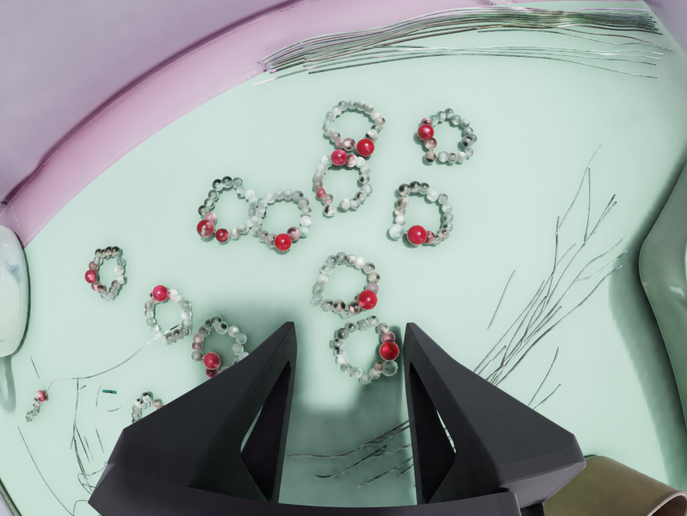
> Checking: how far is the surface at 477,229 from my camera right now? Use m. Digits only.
0.130
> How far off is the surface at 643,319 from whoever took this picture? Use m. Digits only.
0.122
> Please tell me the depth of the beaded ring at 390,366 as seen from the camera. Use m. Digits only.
0.119
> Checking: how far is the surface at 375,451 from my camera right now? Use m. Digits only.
0.121
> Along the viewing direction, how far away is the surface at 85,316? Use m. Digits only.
0.132
